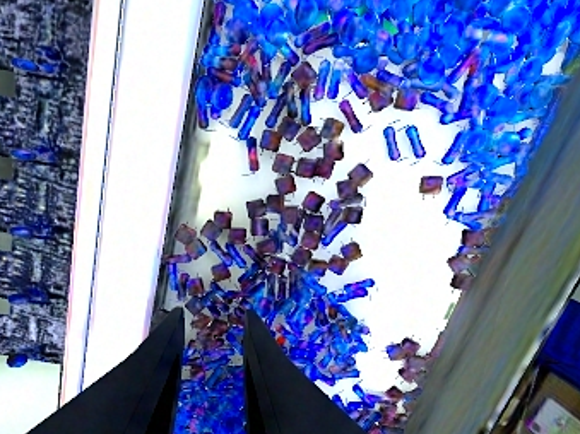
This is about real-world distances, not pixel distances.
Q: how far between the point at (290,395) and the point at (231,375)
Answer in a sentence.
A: From the point at (290,395) to the point at (231,375) it is 160mm.
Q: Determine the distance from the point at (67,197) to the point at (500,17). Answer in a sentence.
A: The point at (500,17) lies at a distance from the point at (67,197) of about 234mm.
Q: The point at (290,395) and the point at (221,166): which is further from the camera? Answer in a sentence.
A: Measured from the camera, the farther of the point at (290,395) and the point at (221,166) is the point at (221,166).
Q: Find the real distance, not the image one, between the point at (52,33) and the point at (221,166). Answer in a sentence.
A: The real-world distance between the point at (52,33) and the point at (221,166) is approximately 106mm.
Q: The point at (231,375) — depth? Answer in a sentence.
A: The camera is separated from the point at (231,375) by 199mm.
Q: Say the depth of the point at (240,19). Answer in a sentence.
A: The range from the camera to the point at (240,19) is 160mm.
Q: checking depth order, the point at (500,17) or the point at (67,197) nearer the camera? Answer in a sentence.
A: Between the point at (67,197) and the point at (500,17), the nearer to the camera turns out to be the point at (67,197).
